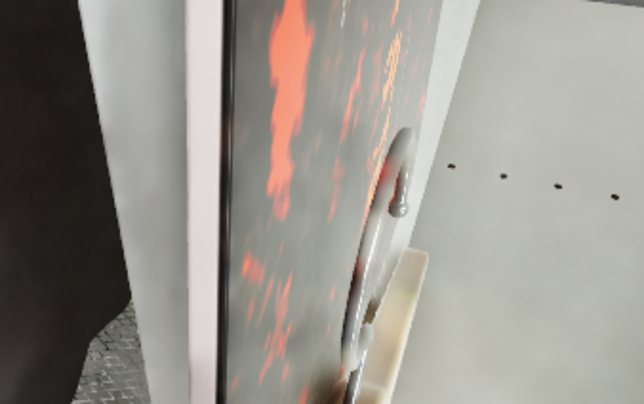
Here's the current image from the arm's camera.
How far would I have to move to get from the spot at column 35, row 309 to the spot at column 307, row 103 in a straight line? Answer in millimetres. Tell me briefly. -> ~199mm
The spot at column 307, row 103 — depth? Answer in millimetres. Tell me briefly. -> Roughly 102mm.
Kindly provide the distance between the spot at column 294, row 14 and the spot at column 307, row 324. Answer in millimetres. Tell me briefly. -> approx 69mm
